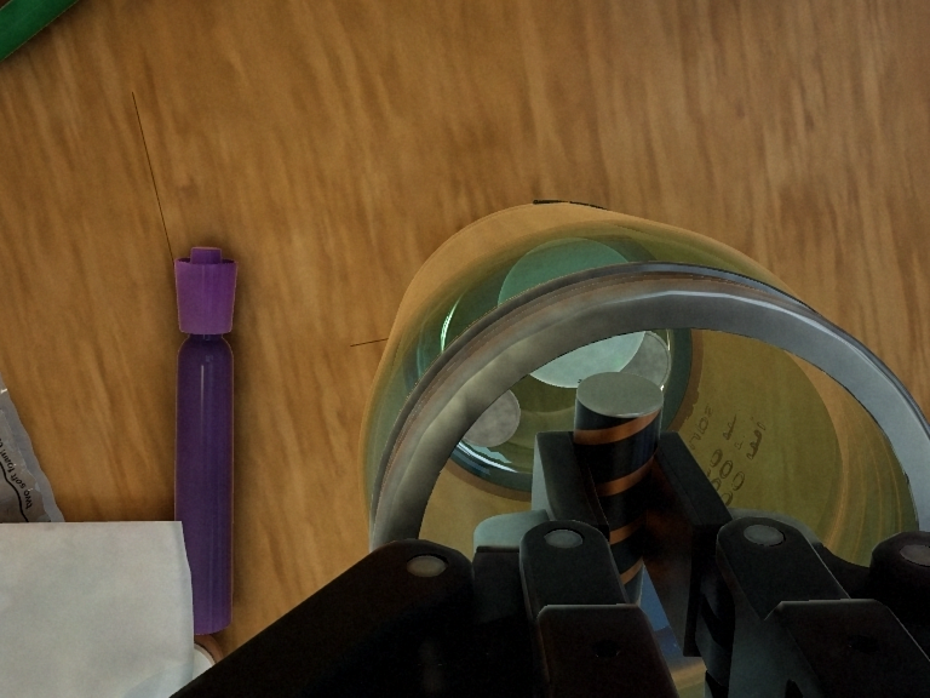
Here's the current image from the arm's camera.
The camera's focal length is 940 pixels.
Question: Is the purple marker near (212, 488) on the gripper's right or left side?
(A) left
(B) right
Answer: (A) left

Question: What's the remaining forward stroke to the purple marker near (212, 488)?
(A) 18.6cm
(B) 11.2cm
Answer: (B) 11.2cm

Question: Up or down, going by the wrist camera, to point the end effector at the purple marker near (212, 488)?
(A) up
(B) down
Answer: (B) down

